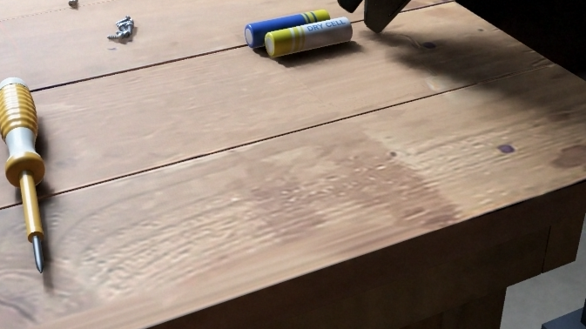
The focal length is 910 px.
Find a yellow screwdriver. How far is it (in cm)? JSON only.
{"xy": [11, 92], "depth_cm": 42.9}
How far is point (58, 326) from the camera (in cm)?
32.1
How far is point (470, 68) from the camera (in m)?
0.498
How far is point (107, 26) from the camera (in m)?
0.538
